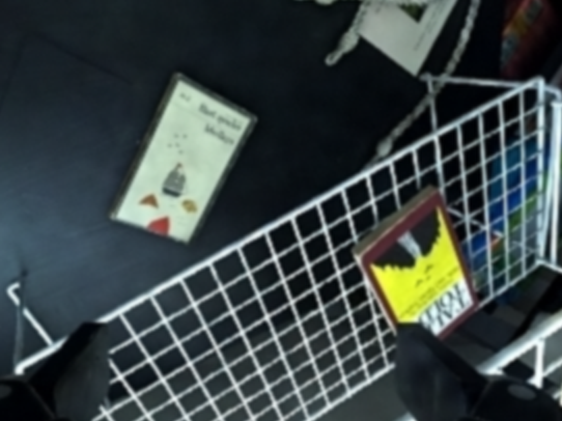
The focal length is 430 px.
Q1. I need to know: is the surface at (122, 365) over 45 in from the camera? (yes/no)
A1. no

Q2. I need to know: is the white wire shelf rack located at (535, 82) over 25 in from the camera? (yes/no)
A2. no

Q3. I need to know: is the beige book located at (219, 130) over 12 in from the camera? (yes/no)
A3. yes

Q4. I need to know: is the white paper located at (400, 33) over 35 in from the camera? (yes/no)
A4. no

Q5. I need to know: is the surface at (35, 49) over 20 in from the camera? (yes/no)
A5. no

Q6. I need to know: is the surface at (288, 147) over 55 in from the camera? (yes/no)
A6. no

